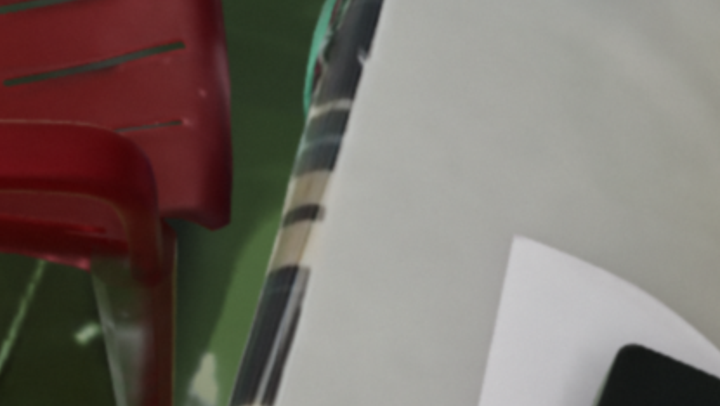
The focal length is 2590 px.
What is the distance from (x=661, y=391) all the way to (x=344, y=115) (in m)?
0.182

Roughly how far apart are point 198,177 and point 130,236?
11.9 centimetres

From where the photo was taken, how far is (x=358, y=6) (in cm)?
109.0

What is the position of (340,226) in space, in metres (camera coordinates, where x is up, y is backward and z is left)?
(-0.009, -1.025, 0.008)

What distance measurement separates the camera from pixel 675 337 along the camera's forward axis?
1022 mm

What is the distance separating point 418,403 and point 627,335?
0.299ft

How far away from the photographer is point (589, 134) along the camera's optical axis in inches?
42.09

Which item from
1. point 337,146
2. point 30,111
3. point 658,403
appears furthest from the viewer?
point 30,111

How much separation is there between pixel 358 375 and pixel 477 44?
6.66 inches

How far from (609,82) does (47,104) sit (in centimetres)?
65.7

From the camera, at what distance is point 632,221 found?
1.050 metres

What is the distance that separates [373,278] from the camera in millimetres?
1015

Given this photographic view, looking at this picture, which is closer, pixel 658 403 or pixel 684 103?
pixel 658 403

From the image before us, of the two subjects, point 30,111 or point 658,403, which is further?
point 30,111

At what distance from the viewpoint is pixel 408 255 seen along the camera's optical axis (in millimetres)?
1023

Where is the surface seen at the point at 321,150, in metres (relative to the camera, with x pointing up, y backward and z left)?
(0.021, -1.048, 0.015)

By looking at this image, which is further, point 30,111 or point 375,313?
point 30,111

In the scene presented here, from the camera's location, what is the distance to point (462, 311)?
1.014 m

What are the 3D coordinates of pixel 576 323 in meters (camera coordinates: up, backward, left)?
(-0.047, -1.018, -0.085)

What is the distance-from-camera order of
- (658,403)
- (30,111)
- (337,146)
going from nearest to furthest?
(658,403), (337,146), (30,111)

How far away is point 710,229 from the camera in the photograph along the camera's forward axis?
1.054m

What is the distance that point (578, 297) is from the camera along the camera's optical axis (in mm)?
1024

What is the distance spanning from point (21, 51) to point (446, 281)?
2.409ft
